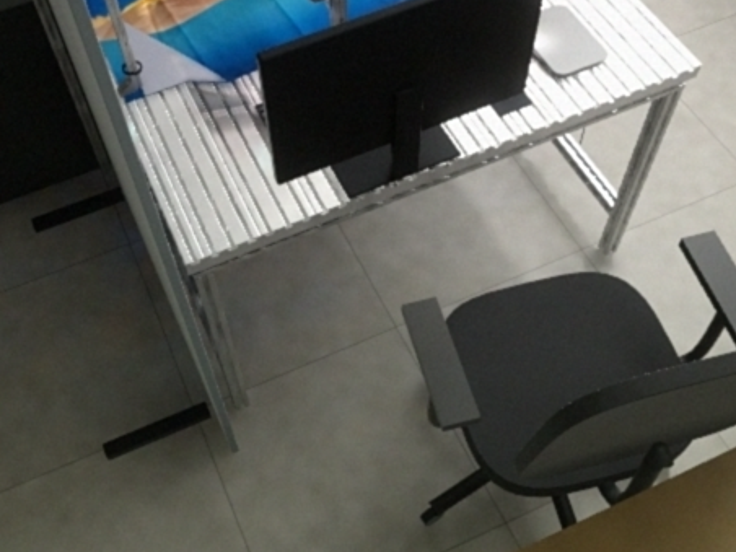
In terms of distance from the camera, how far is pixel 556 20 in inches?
80.78

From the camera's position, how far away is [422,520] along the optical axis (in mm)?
2196

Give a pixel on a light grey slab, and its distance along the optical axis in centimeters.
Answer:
(562,31), 203.2 centimeters

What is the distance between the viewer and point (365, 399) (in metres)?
2.397

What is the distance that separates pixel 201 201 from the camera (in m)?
1.818

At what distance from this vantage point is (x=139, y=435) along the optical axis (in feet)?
7.582

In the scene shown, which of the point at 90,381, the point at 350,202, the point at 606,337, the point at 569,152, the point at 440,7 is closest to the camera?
the point at 440,7

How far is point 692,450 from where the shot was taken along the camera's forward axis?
91.54 inches

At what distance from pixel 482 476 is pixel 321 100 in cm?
106.0

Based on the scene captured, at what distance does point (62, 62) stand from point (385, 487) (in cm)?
140.7

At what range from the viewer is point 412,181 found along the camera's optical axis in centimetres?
186.2

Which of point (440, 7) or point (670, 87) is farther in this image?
point (670, 87)

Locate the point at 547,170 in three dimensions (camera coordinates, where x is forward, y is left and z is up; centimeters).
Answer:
(280.2, -55.5, 32.8)

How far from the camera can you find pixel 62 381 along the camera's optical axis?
2.425m

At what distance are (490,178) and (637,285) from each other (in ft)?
1.782

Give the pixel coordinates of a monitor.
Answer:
(367, 100)

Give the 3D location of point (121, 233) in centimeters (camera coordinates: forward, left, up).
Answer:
(268.6, 75.3, 12.9)

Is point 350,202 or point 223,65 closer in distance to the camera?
point 350,202

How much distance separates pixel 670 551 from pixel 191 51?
4.687ft
